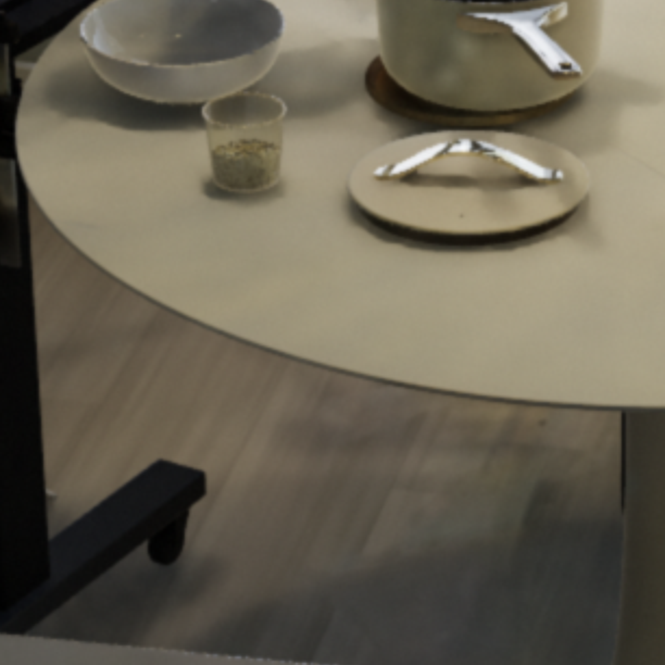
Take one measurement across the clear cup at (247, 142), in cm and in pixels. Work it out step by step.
True size ≈ 6.1 cm
Endpoints: (208, 142), (281, 142)
Apparent size = 281 - 208 = 73 px
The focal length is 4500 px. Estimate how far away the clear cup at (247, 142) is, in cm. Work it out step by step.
Distance = focal length × true size / apparent size = 4500 × 6.1 / 73 = 376.0 cm
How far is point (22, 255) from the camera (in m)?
4.31
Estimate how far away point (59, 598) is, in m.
4.48
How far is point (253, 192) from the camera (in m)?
3.76
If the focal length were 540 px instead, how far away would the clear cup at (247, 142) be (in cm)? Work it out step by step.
Distance = focal length × true size / apparent size = 540 × 6.1 / 73 = 45.1 cm
